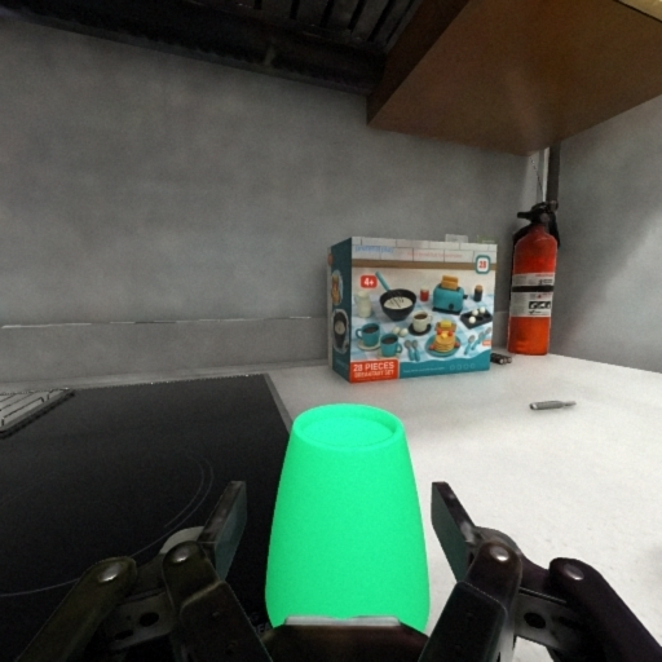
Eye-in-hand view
Input: In this picture, how far from the camera is point 29,506? Use a full sentence.
Output: Point 29,506 appears at a camera distance of 8.0 inches.
Input: quick q: point 508,467 under 7.6 inches from the cam? Yes or no?
Output: No
Input: Which sits further from the lens, the fire extinguisher at 532,247 or the toy kitchen set box at 428,330? Use a full sentence.
Output: Of the toy kitchen set box at 428,330 and the fire extinguisher at 532,247, the one sitting further away is the fire extinguisher.
Input: Guess how far point 256,409 is from the lens. Use a full sentence.
Output: In camera coordinates, point 256,409 has a depth of 14.7 inches.
Input: What's the distance from my viewpoint to point 247,416? Use a full sentence.
Output: The camera is separated from point 247,416 by 13.8 inches.
